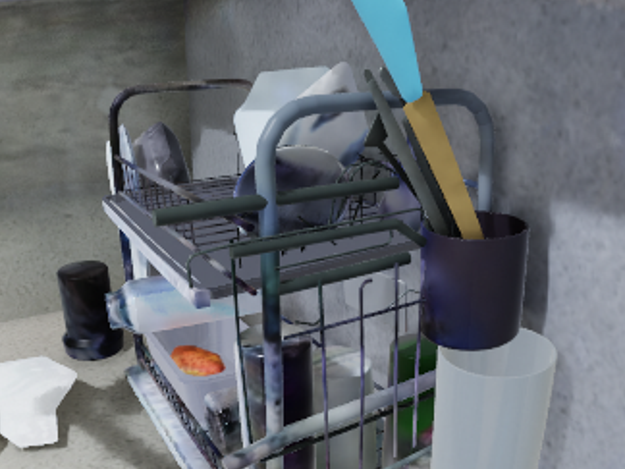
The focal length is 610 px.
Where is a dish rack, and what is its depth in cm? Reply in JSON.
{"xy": [481, 311], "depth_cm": 42.7}
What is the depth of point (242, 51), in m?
0.909
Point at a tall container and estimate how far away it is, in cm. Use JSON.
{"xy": [504, 444], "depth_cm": 41.7}
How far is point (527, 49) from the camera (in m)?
0.445
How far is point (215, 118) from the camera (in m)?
1.047
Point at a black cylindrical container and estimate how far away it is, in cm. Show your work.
Position in the image: (87, 321)
Edge pixels: (85, 260), (94, 360)
Size in pixels = sqrt((94 - 85)**2 + (360 - 260)**2) = 100 px
Real size ~ 15.9 cm
Distance = focal length * real size / size in pixels = 610 * 15.9 / 100 = 97.0 cm
